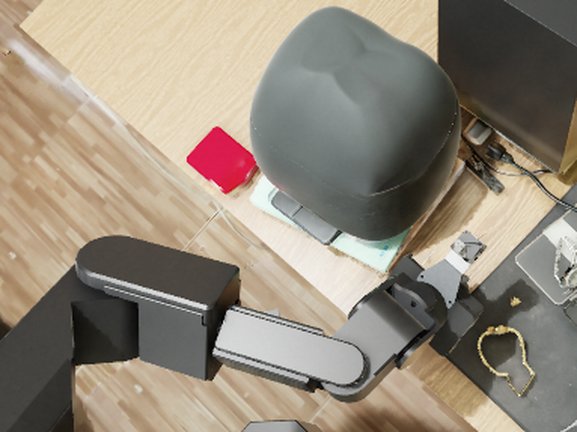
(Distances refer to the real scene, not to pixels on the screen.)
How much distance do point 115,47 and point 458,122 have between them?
546 millimetres

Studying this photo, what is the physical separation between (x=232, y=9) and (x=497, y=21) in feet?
1.60

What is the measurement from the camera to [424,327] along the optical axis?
2.668ft

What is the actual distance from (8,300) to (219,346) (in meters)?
1.35

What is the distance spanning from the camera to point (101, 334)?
83.9 cm

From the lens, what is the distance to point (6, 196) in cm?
208.9

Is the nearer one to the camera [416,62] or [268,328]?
[268,328]

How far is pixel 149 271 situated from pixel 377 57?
32.7cm

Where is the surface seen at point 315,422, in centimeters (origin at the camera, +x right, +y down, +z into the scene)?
(5.8, 44.4, 175.7)

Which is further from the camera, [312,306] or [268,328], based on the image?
[312,306]

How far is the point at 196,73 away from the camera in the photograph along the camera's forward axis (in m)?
1.16

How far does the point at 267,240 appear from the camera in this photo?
1065 mm

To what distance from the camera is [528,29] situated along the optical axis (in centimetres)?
76.9

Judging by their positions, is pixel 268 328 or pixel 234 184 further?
pixel 234 184

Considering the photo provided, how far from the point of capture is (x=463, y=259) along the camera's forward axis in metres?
0.85

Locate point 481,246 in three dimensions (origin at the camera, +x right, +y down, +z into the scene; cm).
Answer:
(19.5, 3.0, 82.8)

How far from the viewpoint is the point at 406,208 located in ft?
3.03
